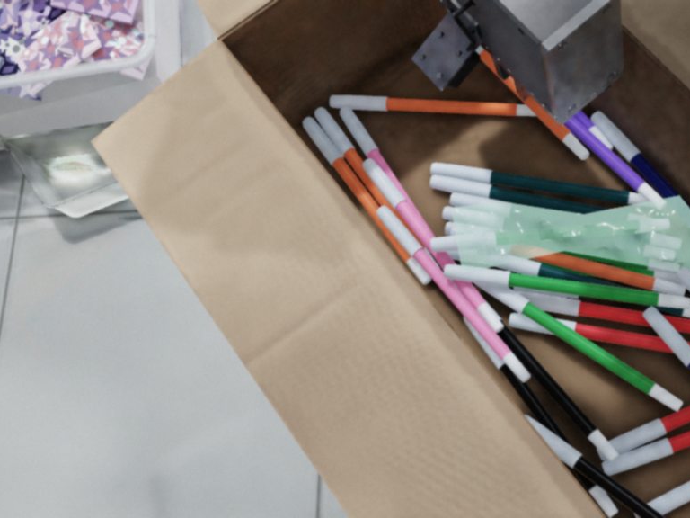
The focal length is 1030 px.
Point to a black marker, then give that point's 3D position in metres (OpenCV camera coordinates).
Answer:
(564,402), at (0.128, 0.083, 0.595)

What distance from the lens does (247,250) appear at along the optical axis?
0.550 metres

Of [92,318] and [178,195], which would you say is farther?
[92,318]

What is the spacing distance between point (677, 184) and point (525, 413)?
6.70 inches

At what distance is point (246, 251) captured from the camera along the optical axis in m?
0.550

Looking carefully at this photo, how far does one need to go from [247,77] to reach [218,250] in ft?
0.340

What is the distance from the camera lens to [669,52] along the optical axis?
539 millimetres

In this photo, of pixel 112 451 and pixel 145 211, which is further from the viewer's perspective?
pixel 112 451

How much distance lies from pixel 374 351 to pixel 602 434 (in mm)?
159

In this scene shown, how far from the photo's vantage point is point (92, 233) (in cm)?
128.9

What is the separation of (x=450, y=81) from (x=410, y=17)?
136 mm

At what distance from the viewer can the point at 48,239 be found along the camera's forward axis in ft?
4.264

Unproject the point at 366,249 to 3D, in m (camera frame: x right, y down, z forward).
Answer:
(0.011, -0.005, 0.538)

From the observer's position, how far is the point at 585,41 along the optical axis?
18.94 inches

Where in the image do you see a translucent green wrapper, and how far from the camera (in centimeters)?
[482, 231], 62.2 centimeters

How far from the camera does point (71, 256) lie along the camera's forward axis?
1.284 metres

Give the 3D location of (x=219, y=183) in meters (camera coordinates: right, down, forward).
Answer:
(-0.068, -0.041, 0.566)

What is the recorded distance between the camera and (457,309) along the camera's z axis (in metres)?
0.644

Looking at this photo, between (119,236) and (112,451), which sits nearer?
(112,451)
